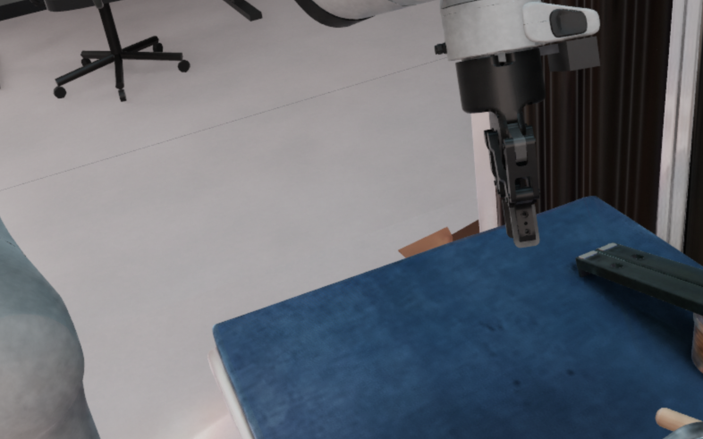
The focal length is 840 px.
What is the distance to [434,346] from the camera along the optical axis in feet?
3.258

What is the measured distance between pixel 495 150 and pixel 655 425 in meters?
0.337

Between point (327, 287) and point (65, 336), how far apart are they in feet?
2.074

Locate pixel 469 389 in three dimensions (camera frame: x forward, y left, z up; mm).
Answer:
(927, -128, -186)

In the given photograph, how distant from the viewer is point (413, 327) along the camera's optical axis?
1.026m

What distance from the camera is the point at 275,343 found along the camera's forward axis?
1.033 meters

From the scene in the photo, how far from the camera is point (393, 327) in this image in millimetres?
1031

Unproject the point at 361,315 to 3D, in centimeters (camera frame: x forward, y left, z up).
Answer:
(105.9, -1.3, -12.0)

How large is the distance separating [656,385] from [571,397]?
0.294ft

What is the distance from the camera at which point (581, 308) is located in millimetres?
1018

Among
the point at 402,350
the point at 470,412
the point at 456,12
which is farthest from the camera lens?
the point at 402,350

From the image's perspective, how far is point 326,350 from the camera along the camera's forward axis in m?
1.011

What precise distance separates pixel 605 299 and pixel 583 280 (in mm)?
45

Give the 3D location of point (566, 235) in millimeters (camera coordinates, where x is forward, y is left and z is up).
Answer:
(1151, -292, -22)

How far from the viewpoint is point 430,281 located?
110.2cm

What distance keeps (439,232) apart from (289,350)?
99.6 centimetres

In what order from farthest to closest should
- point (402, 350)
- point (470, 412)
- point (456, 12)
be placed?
1. point (402, 350)
2. point (470, 412)
3. point (456, 12)

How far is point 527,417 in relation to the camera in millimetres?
883

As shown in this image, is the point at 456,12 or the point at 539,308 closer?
the point at 456,12

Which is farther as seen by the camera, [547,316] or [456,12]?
[547,316]

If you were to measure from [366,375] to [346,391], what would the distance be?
0.031 m

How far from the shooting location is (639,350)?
94.5cm
